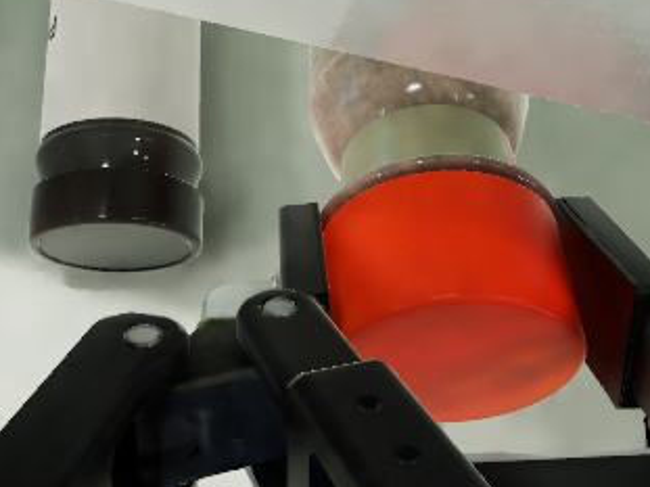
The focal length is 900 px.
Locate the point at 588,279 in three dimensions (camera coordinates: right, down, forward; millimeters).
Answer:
(43, 6, 153)

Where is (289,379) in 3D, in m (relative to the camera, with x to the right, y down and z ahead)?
(-0.004, 0.016, 0.108)

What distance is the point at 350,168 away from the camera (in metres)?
0.169

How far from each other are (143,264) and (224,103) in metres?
0.056

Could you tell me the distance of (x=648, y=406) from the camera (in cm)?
13.7

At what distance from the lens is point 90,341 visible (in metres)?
0.116

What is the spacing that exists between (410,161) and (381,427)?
6.7 centimetres

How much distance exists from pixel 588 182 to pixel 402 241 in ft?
0.417

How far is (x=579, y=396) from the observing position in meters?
0.238

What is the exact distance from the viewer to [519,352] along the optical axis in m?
0.149

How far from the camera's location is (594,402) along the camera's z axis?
0.779 ft

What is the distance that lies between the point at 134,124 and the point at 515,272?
0.381 feet

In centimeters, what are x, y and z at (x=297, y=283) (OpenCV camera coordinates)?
(-0.4, 0.6, 13.6)

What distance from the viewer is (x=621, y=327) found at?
141 mm

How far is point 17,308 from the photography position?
0.828 ft

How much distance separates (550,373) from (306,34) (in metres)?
0.072

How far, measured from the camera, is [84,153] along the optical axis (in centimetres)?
21.8
